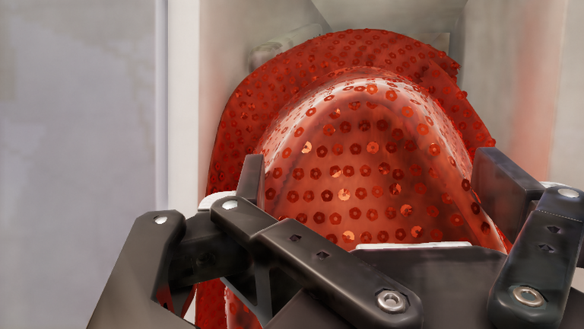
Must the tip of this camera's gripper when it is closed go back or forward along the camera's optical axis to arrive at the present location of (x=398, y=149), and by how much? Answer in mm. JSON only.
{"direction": "back", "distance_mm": 20}

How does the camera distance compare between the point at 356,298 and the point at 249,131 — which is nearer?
the point at 356,298

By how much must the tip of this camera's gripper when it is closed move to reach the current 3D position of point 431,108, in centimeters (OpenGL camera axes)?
(3.3, 2.3, -0.7)

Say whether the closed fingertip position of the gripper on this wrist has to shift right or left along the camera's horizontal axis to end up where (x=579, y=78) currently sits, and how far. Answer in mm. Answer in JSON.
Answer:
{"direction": "right", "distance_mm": 88}

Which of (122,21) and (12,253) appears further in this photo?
(12,253)

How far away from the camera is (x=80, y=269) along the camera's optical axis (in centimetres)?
23.7

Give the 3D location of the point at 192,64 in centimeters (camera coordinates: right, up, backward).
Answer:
(-5.4, 5.4, -21.1)

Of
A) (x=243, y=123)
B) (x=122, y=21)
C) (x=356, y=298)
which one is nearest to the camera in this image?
(x=356, y=298)

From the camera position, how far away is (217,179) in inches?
9.20

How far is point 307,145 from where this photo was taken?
15.0 cm

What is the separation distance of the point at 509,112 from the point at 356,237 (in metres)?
0.148

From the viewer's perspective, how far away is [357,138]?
15.5 centimetres

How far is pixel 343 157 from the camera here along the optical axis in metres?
0.155

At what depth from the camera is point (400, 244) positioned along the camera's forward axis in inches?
3.90

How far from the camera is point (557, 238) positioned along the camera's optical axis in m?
0.087

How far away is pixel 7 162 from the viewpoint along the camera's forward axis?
0.797ft

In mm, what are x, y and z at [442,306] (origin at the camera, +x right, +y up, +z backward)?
(31, -29, -79)

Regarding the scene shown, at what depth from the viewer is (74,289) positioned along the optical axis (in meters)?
0.240

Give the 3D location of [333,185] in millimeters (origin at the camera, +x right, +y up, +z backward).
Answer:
(16, -8, -154)

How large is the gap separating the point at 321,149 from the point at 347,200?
2.3cm

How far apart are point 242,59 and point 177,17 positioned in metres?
0.063

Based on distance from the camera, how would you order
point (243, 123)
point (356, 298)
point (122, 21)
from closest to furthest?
1. point (356, 298)
2. point (122, 21)
3. point (243, 123)

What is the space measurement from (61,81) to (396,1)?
14.07 inches

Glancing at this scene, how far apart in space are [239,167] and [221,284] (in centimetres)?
7.5

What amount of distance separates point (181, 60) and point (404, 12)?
14.17 inches

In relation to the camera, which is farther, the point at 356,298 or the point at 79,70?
the point at 79,70

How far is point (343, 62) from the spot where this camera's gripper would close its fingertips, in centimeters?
8.3
